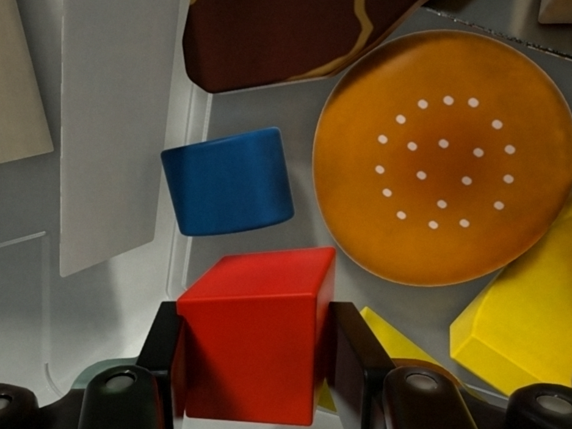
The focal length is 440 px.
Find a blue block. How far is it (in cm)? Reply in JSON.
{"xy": [238, 168], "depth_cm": 12.9}
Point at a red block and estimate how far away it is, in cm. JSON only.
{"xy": [270, 376], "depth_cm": 10.2}
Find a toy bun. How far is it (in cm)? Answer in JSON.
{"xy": [409, 200], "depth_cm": 12.2}
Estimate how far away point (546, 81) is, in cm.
10.9
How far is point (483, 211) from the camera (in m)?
0.117
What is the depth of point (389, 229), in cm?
12.7
